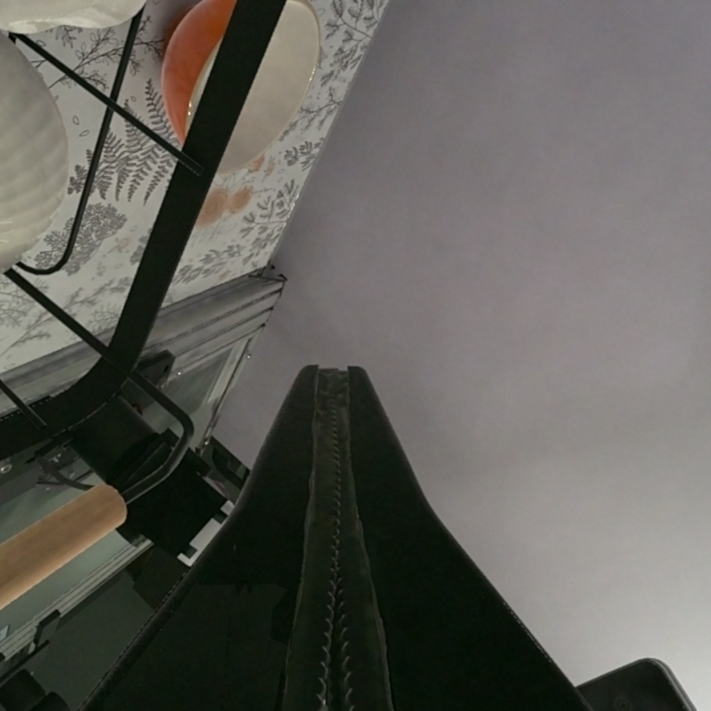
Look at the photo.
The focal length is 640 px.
Euclidean distance to the spot at (136, 182) from fingertips - 40.2 cm.
